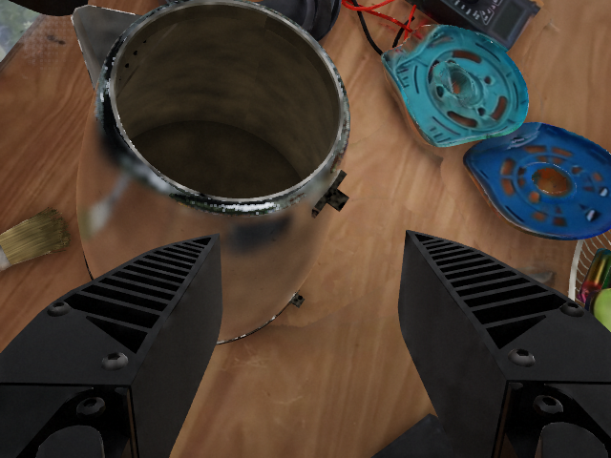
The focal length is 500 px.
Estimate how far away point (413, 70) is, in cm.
44.0
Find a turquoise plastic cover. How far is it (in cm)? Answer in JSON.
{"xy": [449, 71], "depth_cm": 44.6}
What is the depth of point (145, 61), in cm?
25.3
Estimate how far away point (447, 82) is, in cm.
45.8
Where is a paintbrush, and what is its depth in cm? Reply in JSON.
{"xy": [41, 239], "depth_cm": 32.2}
